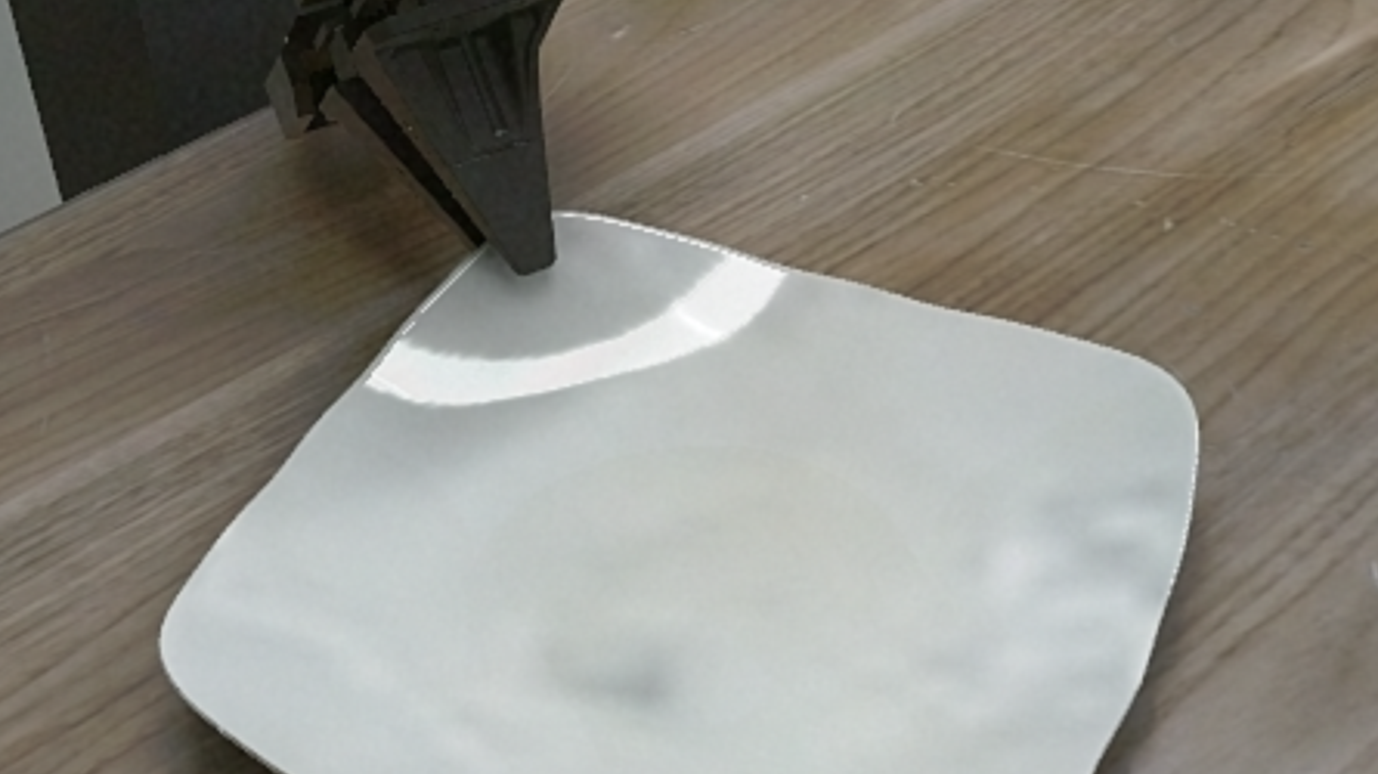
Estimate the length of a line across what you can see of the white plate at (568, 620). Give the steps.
Actual span: about 21.2 cm
Edge pixels: (272, 479), (1129, 704)
Apparent span = sqrt((1129 - 272)^2 + (704 - 479)^2) = 886 px
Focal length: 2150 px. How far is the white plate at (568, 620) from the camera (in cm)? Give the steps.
Distance = focal length * actual span / apparent span = 2150 * 21.2 / 886 = 51.4 cm
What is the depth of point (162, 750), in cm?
49.8
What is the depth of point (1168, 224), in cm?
61.8
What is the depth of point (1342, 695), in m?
0.484
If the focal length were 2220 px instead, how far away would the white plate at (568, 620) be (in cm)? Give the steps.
Distance = focal length * actual span / apparent span = 2220 * 21.2 / 886 = 53.1 cm
